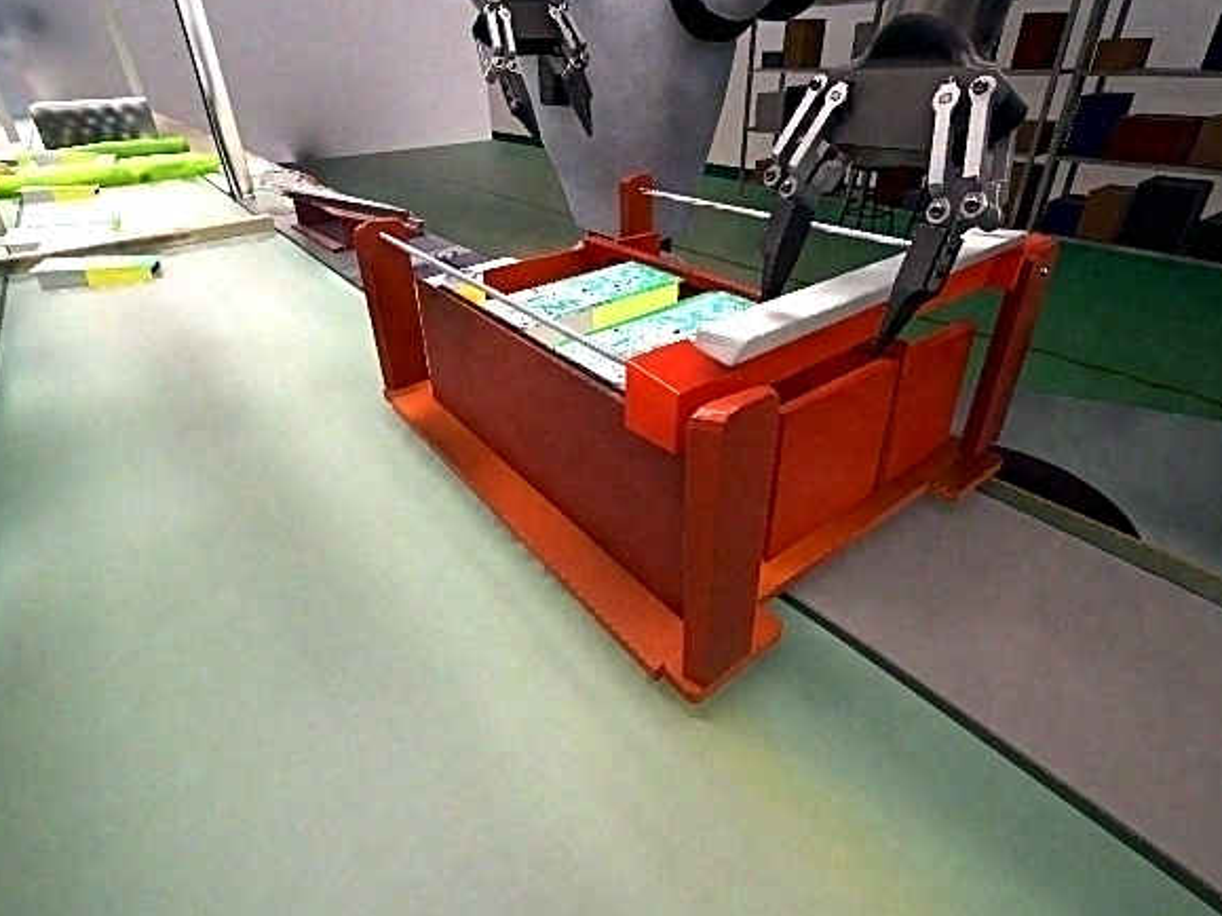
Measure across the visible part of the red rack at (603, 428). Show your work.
True size ≈ 50.1 cm
Edges: (384, 395), (976, 485)
Size in the image = √((976 - 384)² + (485 - 395)²) = 599 px
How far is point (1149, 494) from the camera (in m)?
0.740
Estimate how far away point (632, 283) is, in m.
0.525
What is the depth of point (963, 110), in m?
0.261
